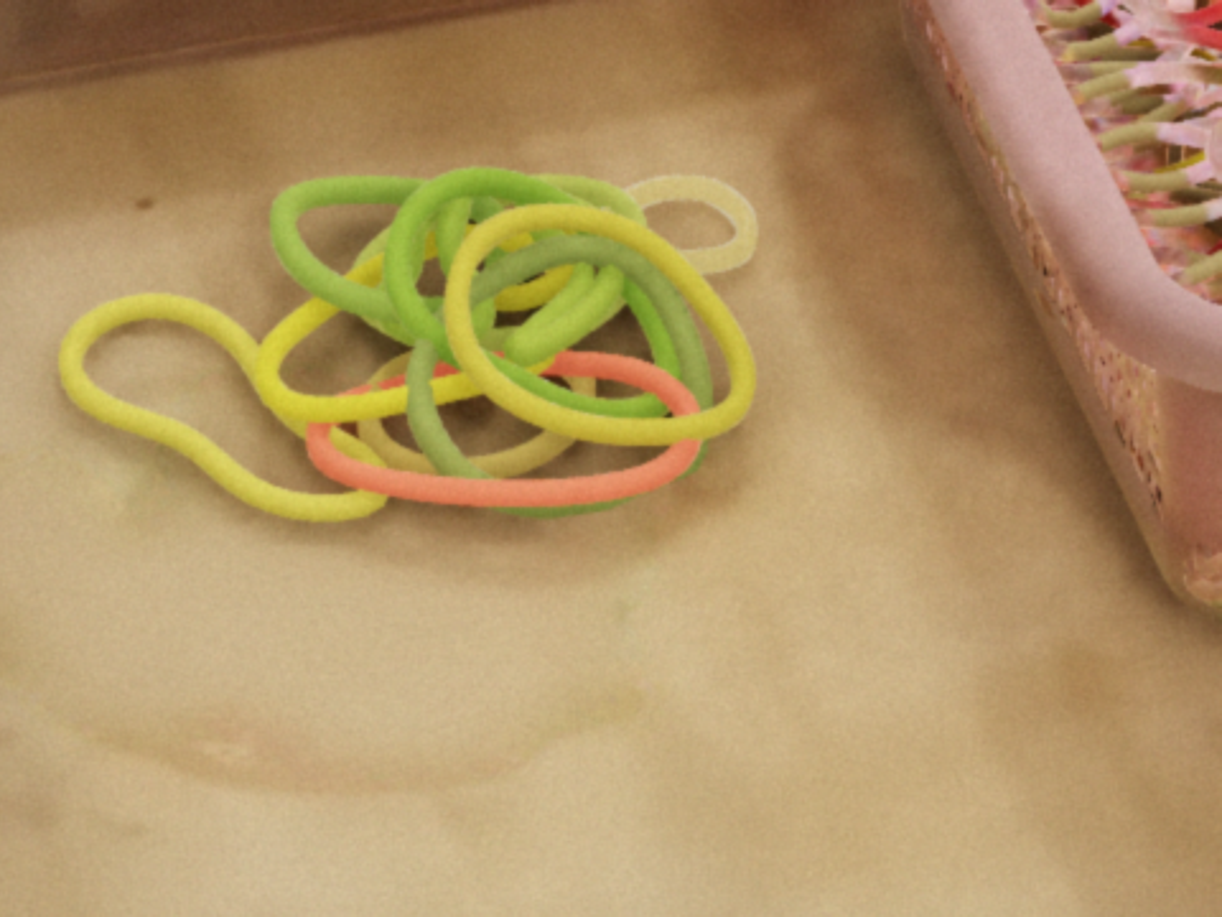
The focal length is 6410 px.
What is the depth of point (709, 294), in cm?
72.0
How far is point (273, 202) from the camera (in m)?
0.735
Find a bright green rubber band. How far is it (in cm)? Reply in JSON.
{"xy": [411, 217], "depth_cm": 72.4}
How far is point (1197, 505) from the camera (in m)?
0.680
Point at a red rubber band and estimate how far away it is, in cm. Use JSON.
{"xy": [668, 459], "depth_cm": 70.3}
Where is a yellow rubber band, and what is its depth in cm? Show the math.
Location: (714, 304)
Endpoints: (445, 288), (755, 365)
Span in pixels = √((755 - 445)² + (365 - 288)²) = 319 px
Actual span ≈ 3.6 cm
Distance from the camera = focal length × actual span / span in pixels = 6410 × 3.6 / 319 = 72.3 cm
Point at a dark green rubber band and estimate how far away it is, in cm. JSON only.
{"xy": [640, 273], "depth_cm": 72.4}
